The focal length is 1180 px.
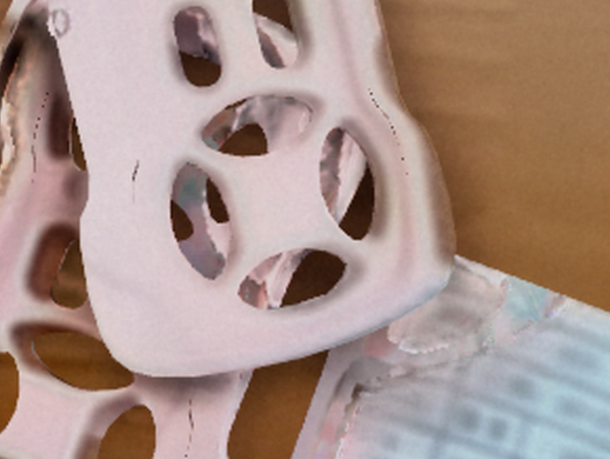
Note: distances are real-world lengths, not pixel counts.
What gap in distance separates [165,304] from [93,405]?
0.094ft

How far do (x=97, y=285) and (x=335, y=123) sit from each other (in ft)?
0.129

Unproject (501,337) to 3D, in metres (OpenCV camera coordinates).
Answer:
(0.029, 0.016, 0.178)

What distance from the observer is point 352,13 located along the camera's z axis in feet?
0.538

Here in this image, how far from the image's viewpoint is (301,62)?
0.532ft

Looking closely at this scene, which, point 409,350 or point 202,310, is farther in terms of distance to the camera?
point 409,350

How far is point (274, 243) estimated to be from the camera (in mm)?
160

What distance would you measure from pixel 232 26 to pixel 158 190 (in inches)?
0.97

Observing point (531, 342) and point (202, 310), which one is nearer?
point (202, 310)

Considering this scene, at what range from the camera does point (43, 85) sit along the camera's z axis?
17.4cm

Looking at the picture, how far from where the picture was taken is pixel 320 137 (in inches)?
6.38

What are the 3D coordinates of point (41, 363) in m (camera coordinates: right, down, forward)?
(-0.040, 0.020, 0.176)

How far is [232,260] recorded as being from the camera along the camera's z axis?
159 millimetres

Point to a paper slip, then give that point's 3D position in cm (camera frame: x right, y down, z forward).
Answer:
(545,455), at (3.6, 3.4, 17.9)

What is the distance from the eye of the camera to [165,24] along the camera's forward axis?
6.26 inches

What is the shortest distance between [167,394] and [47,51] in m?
0.054

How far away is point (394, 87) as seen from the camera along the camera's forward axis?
16.7 cm
